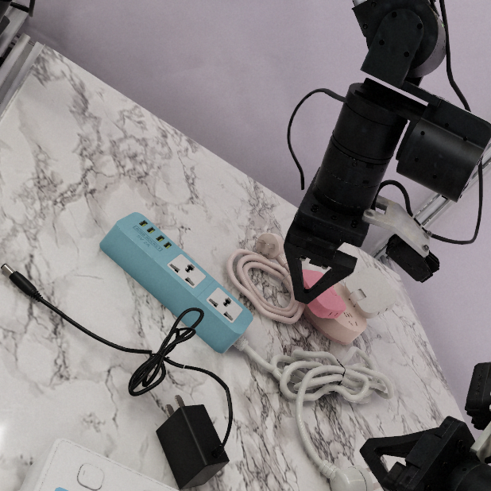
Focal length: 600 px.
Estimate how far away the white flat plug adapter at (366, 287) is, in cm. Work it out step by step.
Physical size ≈ 6.7 cm
Edge pixels: (356, 272), (383, 312)
Size in the image = √((383 − 356)² + (312 − 272)²) = 48 px
Depth = focal length × physical size / size in the image = 600 × 6.7 / 48 = 83.8 cm
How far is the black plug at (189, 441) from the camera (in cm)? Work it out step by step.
Physical size ≈ 5.8 cm
Edge pixels: (176, 410), (207, 481)
Size in the image = √((207 − 176)² + (481 − 410)²) = 77 px
Depth = focal length × physical size / size in the image = 600 × 5.8 / 77 = 45.2 cm
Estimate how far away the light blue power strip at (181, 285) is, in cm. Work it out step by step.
Physical size ≈ 17.1 cm
Edge pixels: (113, 224), (247, 343)
Size in the image = √((247 − 113)² + (343 − 224)²) = 179 px
Depth = focal length × physical size / size in the image = 600 × 17.1 / 179 = 57.3 cm
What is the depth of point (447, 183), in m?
0.489
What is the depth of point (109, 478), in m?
0.366
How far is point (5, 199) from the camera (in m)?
0.524
